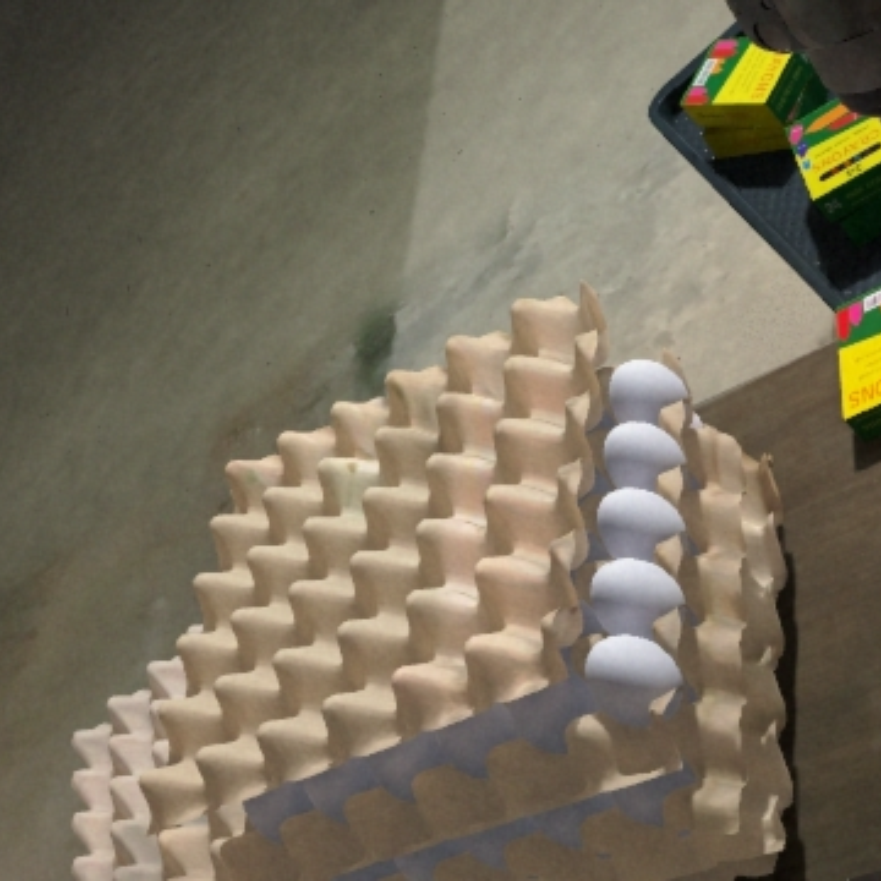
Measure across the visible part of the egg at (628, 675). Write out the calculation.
Physical size ≈ 4.0 cm
Edges: (602, 711), (654, 643)
Apparent size = √((654 − 602)² + (711 − 643)²) = 86 px
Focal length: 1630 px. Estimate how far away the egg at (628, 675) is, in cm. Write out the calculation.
Depth = focal length × physical size / apparent size = 1630 × 4.0 / 86 = 75.8 cm
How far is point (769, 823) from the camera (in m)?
0.81
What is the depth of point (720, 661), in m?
0.82
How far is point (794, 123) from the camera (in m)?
1.22
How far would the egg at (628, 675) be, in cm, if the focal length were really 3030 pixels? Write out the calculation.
Depth = focal length × physical size / apparent size = 3030 × 4.0 / 86 = 140.9 cm
